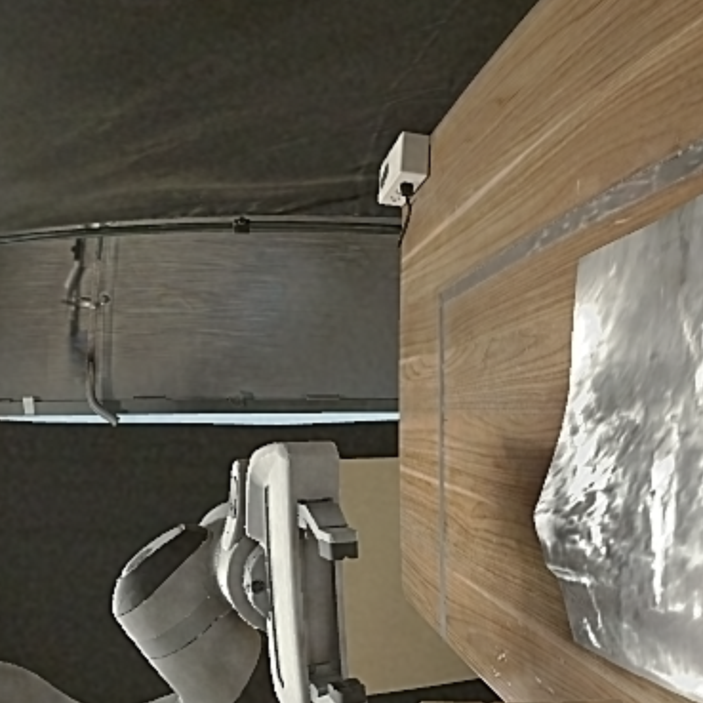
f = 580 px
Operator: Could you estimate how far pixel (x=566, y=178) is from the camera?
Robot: around 0.449 m
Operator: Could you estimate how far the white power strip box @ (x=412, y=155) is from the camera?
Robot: around 0.833 m
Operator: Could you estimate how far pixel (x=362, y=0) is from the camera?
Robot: around 0.534 m
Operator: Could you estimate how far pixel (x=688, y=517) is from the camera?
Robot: around 0.285 m
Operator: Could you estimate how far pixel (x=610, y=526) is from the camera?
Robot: around 0.359 m
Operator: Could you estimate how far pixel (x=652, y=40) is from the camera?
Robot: around 0.332 m
